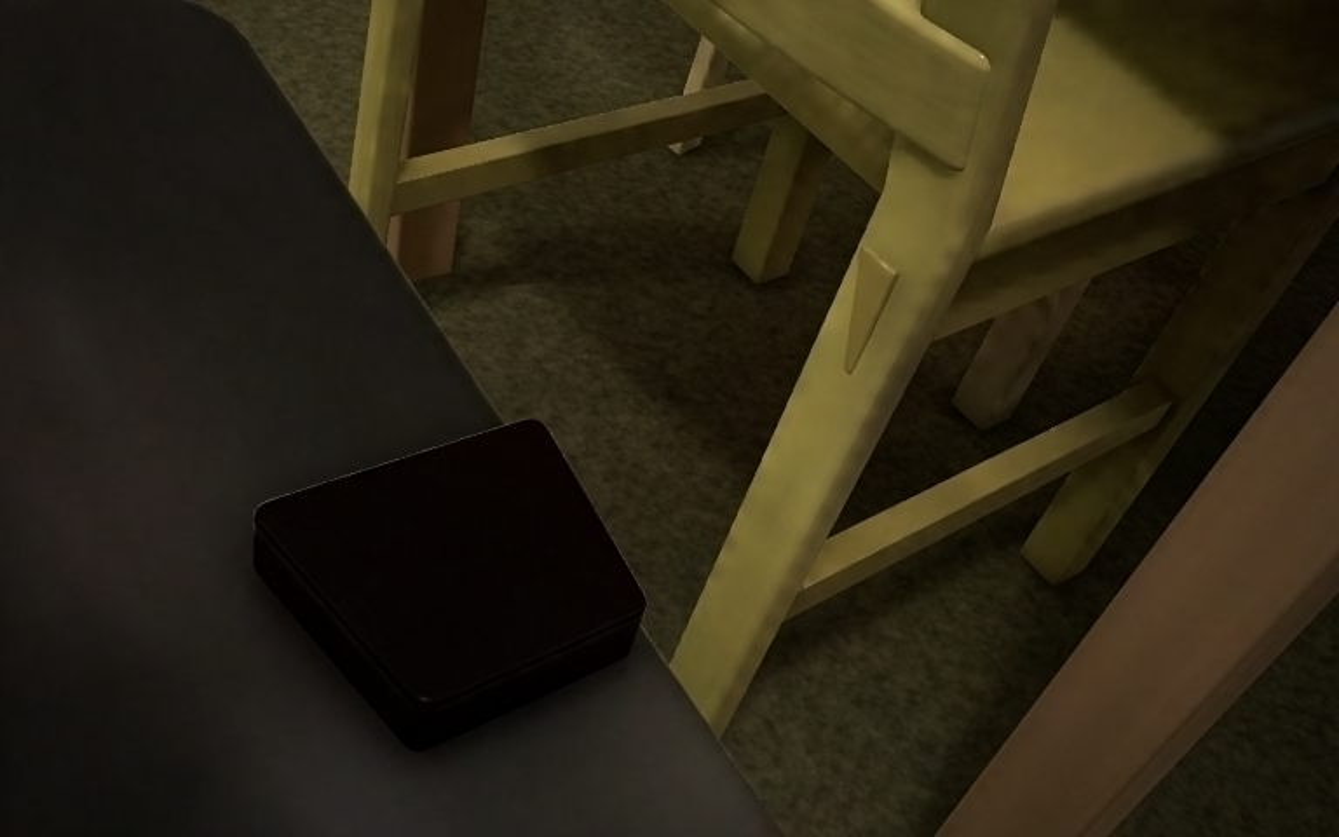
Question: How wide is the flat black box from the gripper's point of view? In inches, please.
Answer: 2.9 inches

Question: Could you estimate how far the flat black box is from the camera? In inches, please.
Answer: 12.7 inches

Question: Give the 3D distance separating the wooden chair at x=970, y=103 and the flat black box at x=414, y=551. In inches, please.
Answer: 9.6 inches

